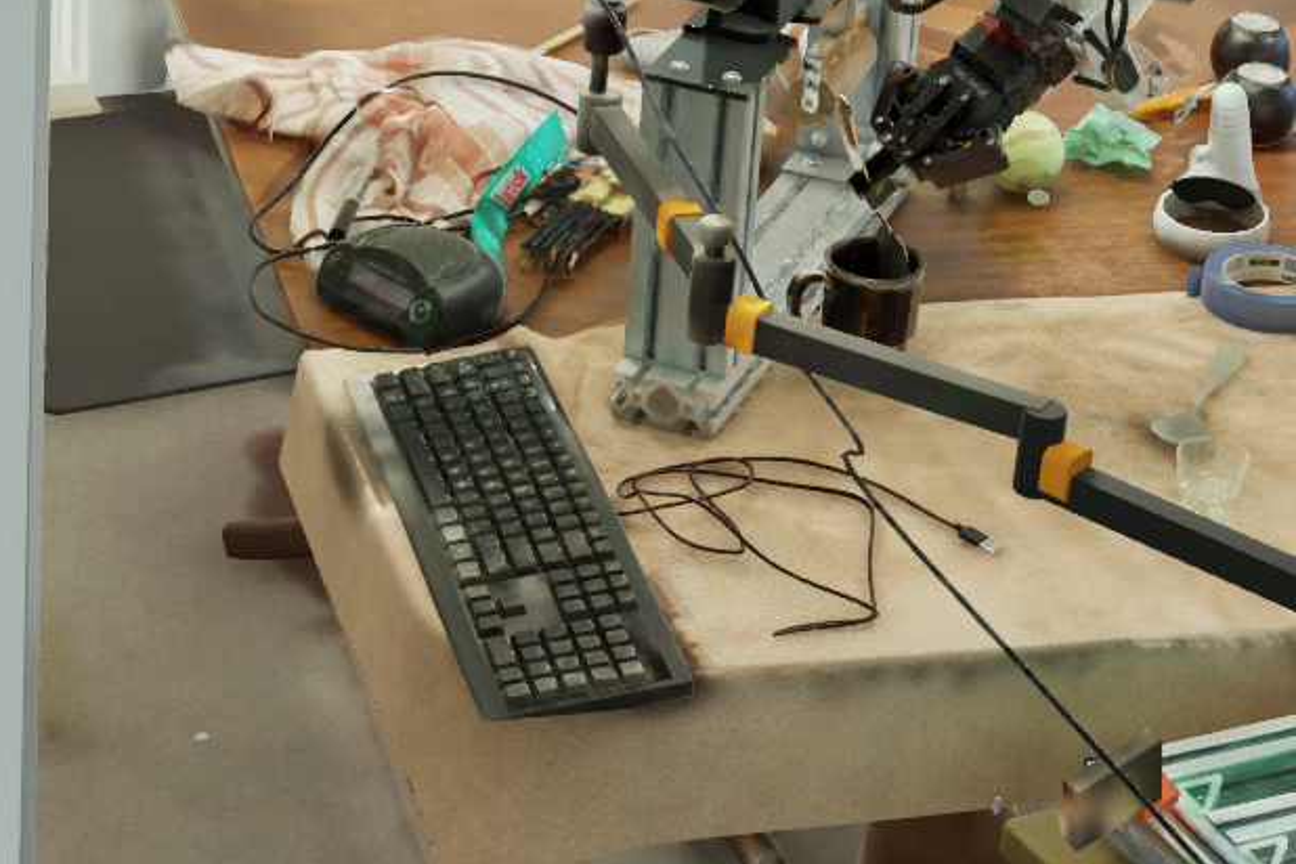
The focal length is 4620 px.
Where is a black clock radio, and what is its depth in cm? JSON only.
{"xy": [418, 292], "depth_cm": 345.1}
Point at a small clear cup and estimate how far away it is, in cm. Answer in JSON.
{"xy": [1211, 472], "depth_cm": 322.1}
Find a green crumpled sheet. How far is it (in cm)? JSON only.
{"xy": [1099, 124], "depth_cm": 378.4}
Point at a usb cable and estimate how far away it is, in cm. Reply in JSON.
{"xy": [718, 512], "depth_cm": 323.4}
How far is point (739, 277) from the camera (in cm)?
331.3
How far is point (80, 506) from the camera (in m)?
4.702
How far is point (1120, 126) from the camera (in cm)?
379.1
